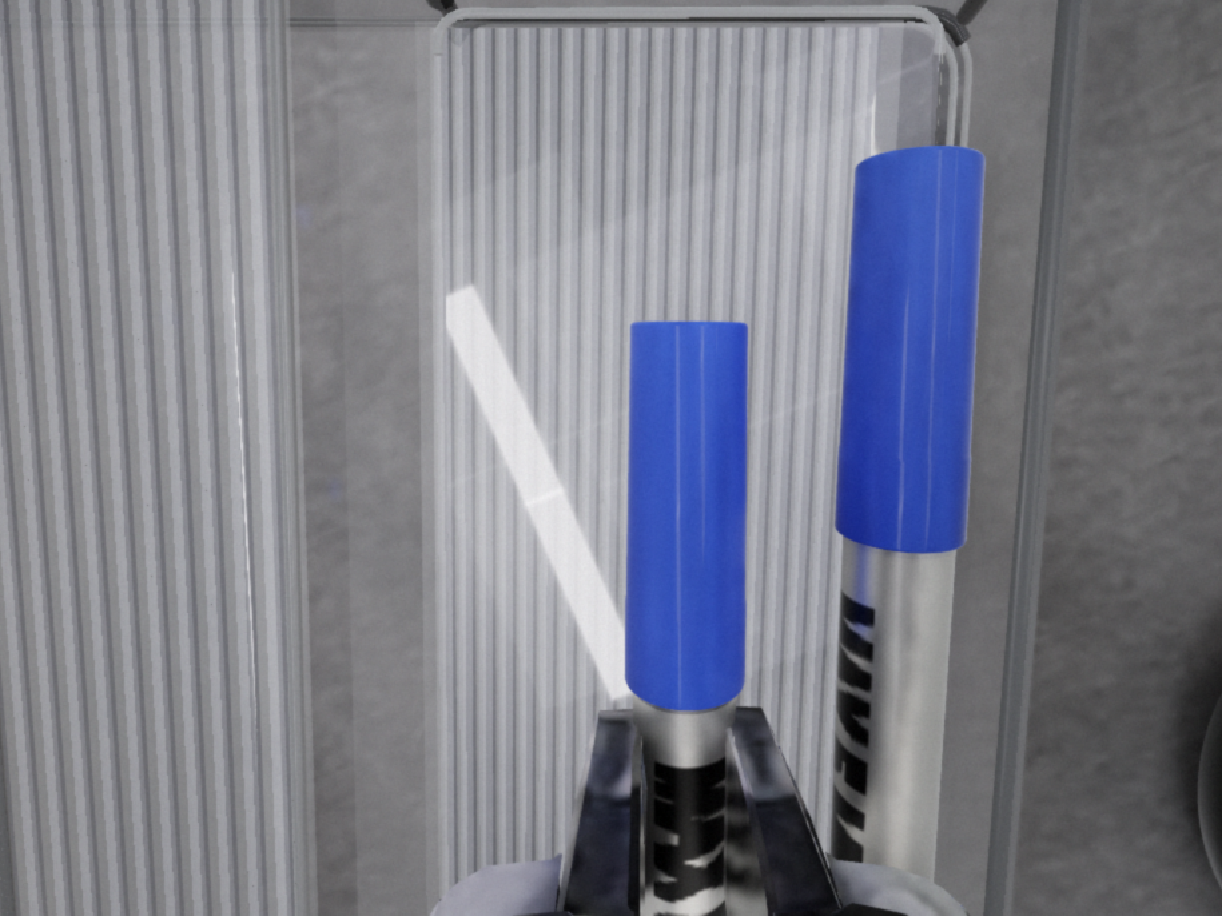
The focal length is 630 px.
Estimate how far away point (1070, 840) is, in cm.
10.4
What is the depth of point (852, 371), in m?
0.08
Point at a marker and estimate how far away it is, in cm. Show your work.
Position in the image: (910, 732)
Edges: (836, 706), (943, 713)
Apparent size = √((943 − 836)² + (713 − 706)²) = 107 px
Physical size ≈ 1.3 cm
Distance from the camera = focal length × physical size ÷ apparent size = 630 × 1.3 ÷ 107 = 7.7 cm
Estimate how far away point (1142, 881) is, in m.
0.10
